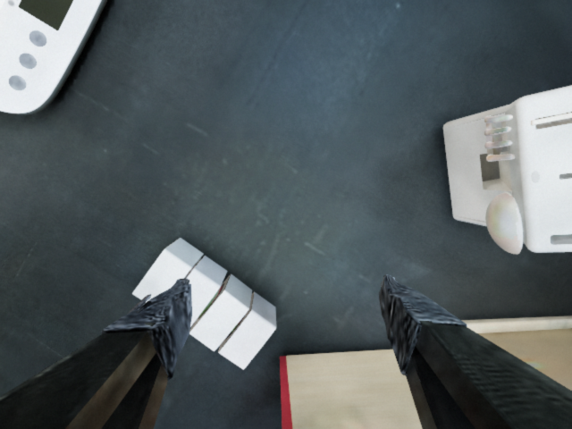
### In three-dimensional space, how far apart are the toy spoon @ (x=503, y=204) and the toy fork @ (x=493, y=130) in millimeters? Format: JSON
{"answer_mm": 34}

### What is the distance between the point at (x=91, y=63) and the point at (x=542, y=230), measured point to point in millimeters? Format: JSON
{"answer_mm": 282}

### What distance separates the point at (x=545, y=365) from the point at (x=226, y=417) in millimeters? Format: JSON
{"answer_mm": 230}

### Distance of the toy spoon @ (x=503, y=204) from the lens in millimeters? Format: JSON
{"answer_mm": 149}

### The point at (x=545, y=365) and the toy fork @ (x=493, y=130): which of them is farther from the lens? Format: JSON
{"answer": "point at (x=545, y=365)"}

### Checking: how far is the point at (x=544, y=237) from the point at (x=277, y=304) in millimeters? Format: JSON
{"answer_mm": 171}

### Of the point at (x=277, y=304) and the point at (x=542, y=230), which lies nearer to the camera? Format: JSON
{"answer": "point at (x=542, y=230)"}

